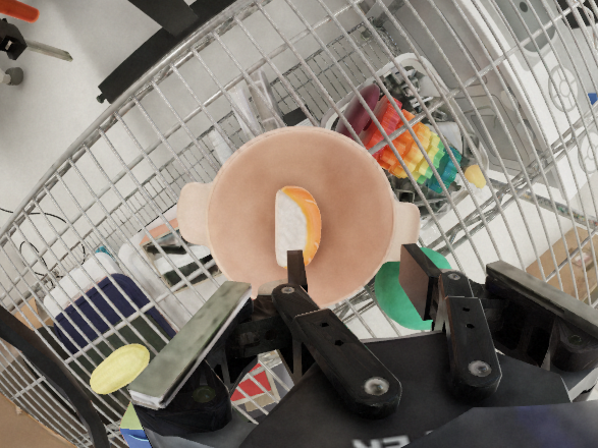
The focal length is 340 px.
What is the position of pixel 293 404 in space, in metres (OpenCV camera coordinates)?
(-0.001, 0.042, 0.073)

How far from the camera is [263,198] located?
0.258 m

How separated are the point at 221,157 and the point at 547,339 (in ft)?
2.476

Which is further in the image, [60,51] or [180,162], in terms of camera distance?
[60,51]

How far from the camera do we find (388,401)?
6.4cm

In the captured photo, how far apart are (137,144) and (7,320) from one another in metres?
0.223

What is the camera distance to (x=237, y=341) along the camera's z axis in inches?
4.50

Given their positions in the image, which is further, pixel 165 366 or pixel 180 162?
pixel 180 162

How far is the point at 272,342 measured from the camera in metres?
0.117

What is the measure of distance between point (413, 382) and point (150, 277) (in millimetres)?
753

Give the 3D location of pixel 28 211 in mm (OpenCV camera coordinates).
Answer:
(-268, -8, 267)

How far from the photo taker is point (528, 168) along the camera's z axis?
11.48 inches

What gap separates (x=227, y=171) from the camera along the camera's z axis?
216 mm

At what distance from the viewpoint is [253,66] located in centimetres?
23.5

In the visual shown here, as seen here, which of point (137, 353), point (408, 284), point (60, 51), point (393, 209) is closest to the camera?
point (408, 284)

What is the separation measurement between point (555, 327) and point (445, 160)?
61.2cm

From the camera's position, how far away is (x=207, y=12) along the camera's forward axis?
29.86 inches
